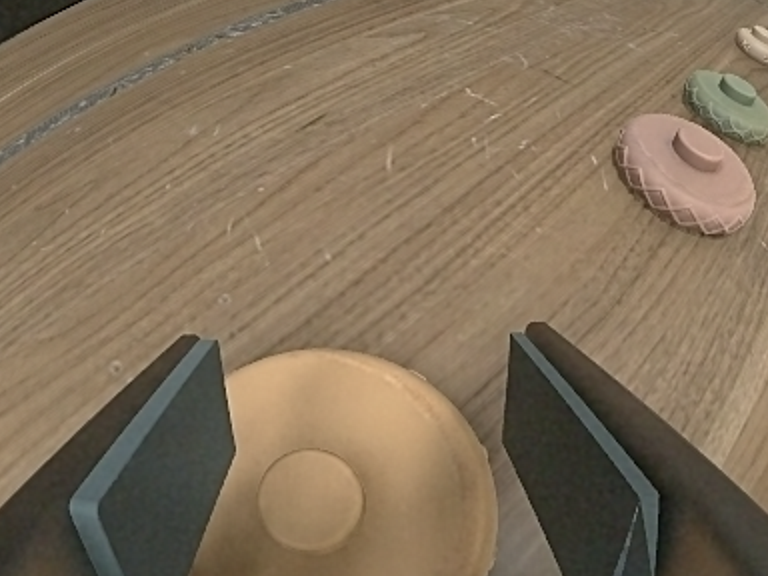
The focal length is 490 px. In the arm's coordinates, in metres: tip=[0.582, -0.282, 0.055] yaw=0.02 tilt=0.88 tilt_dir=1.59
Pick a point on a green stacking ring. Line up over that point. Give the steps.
Green stacking ring: pixel (721, 111)
Where the gripper would land: (370, 466)
Gap right in the picture ≈ 0.209 m
Gap up in the picture ≈ 0.172 m
Picture right, in the arm's axes = (cos(yaw), sin(yaw)) = (cos(0.02), sin(0.02)) = (1.000, 0.020)
Picture up, in the arm's axes = (-sin(yaw), cos(yaw)) = (-0.020, 1.000)
Move = gap right × picture right + gap up × picture up = 0.209 × (1.000, 0.020) + 0.172 × (-0.020, 1.000) = (0.206, 0.176) m
Goal = tip + move = (0.582, -0.282) + (0.206, 0.176) = (0.788, -0.106) m
Distance to move = √(0.206² + 0.176²) = 0.271 m
Lined up to begin with (within 0.02 m)? 0.271 ≥ 0.02, so no
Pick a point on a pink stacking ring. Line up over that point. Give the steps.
Pink stacking ring: pixel (655, 159)
Where the gripper would land: (370, 466)
Gap right in the picture ≈ 0.129 m
Gap up in the picture ≈ 0.117 m
Picture right, in the arm's axes = (cos(yaw), sin(yaw)) = (cos(0.02), sin(0.02)) = (1.000, 0.020)
Picture up, in the arm's axes = (-sin(yaw), cos(yaw)) = (-0.020, 1.000)
Move = gap right × picture right + gap up × picture up = 0.129 × (1.000, 0.020) + 0.117 × (-0.020, 1.000) = (0.127, 0.120) m
Goal = tip + move = (0.582, -0.282) + (0.127, 0.120) = (0.709, -0.162) m
Distance to move = √(0.127² + 0.120²) = 0.175 m
Lined up to begin with (within 0.02 m)? 0.175 ≥ 0.02, so no
